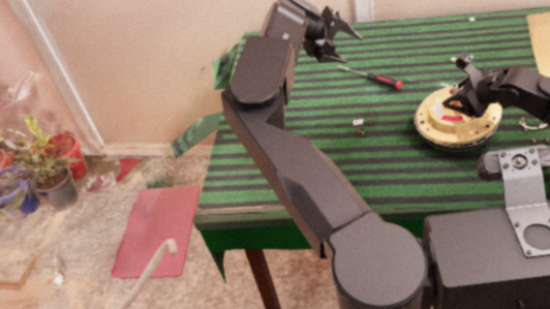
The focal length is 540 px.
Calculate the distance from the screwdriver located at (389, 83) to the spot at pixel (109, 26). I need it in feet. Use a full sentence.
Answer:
The direct distance between the screwdriver located at (389, 83) and the spot at pixel (109, 26) works out to 3.8 ft.
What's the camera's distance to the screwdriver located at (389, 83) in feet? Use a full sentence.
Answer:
The range from the camera to the screwdriver located at (389, 83) is 4.8 ft.
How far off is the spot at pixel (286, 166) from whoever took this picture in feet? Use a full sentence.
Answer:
From the viewpoint of this photo, the spot at pixel (286, 166) is 2.6 ft away.
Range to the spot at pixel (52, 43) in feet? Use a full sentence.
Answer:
The range from the camera to the spot at pixel (52, 43) is 7.2 ft.
